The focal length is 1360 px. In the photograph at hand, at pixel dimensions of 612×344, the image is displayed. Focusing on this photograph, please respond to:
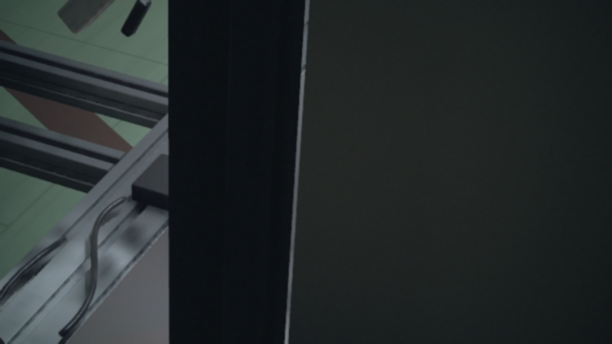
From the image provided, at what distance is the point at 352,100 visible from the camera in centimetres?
53.7

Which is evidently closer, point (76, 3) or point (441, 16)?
point (441, 16)

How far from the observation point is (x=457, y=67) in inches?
20.09

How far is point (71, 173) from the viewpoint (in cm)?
111.2

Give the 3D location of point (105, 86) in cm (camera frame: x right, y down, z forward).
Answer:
(-17.5, -7.5, 118.9)

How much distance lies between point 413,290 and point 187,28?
0.155 meters

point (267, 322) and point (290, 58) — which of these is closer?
point (290, 58)

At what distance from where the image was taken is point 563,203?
0.522 meters

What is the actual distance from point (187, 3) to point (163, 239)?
0.530 meters

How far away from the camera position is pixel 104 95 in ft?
3.912

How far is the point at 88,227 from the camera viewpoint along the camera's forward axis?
1021mm

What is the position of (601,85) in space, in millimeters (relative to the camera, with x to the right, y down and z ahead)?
(106, -31, 490)

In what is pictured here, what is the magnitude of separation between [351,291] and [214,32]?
141 mm

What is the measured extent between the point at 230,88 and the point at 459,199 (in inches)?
4.09

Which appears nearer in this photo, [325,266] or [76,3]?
[325,266]

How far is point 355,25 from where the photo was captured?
519 millimetres

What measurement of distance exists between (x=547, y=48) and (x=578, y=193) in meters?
0.061

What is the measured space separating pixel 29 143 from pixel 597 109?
696mm

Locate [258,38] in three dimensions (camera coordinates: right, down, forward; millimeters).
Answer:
(-17, -48, 490)

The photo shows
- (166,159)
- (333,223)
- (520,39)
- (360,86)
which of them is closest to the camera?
(520,39)

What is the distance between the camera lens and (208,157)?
21.29 inches

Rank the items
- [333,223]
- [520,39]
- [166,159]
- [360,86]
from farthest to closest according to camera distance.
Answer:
[166,159]
[333,223]
[360,86]
[520,39]

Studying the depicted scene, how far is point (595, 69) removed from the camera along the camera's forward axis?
0.488m
